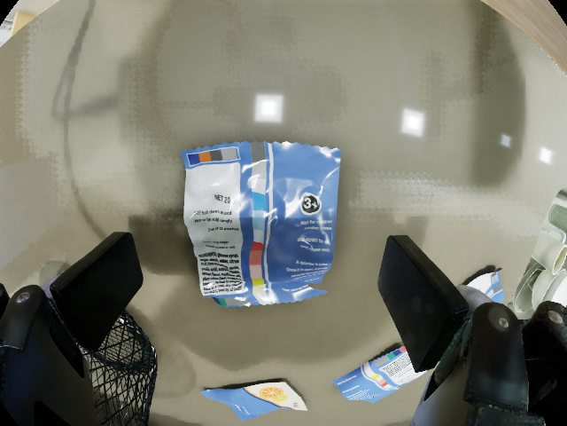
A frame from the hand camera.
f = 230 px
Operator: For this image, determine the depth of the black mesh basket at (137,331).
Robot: 13.5 cm
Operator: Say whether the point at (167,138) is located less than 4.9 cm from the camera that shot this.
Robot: no
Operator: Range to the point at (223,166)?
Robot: 9.2 cm
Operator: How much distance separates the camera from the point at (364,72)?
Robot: 8.3 cm
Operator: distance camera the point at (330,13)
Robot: 7.4 cm
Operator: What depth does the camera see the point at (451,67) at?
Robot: 7.9 cm
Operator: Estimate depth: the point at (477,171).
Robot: 9.7 cm
